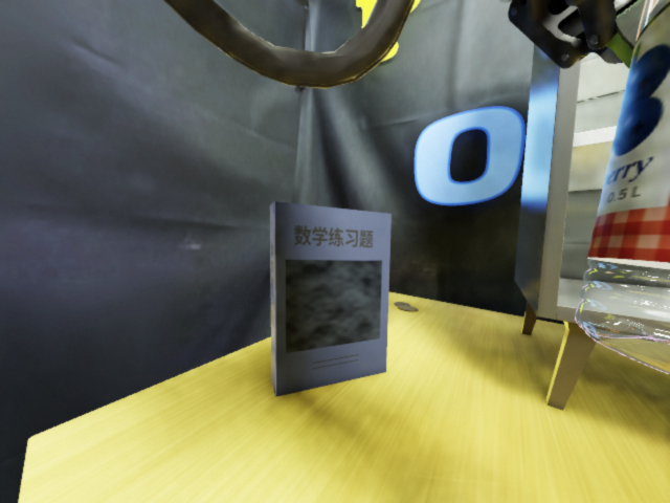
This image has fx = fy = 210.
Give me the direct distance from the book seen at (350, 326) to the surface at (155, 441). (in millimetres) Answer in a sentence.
That's roughly 234 millimetres.
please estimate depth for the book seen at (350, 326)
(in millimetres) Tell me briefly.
About 299 millimetres from the camera.
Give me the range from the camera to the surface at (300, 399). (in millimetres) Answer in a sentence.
That's 266 millimetres.
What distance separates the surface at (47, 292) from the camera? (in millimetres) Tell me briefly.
Close to 508 millimetres.
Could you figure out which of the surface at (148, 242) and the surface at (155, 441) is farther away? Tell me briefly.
The surface at (148, 242), I'd say.
